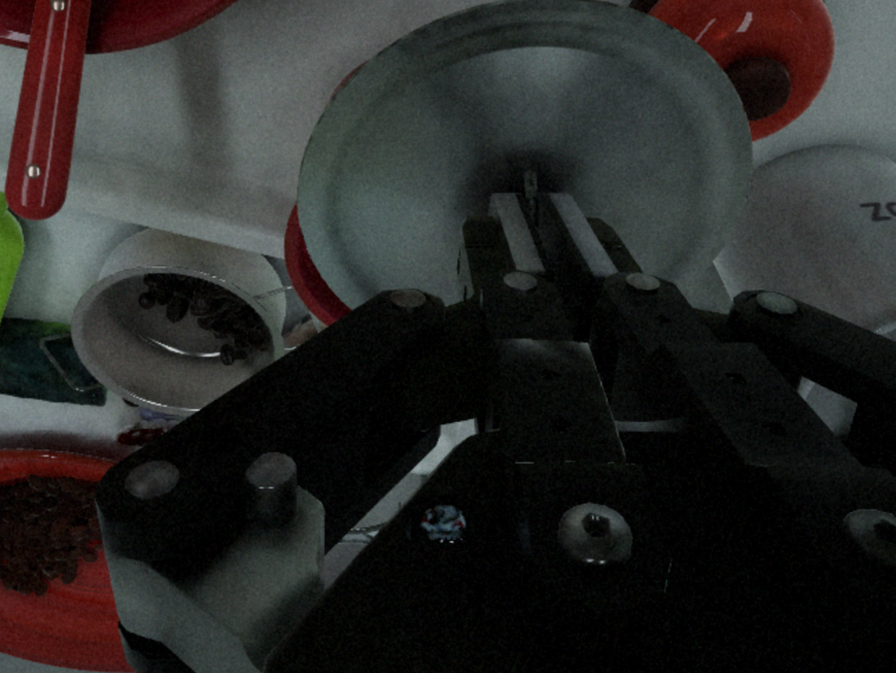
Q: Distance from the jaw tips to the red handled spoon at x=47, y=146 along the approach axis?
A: 6.8 cm from the fingertips.
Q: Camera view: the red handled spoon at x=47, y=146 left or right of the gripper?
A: Going by the photo, left.
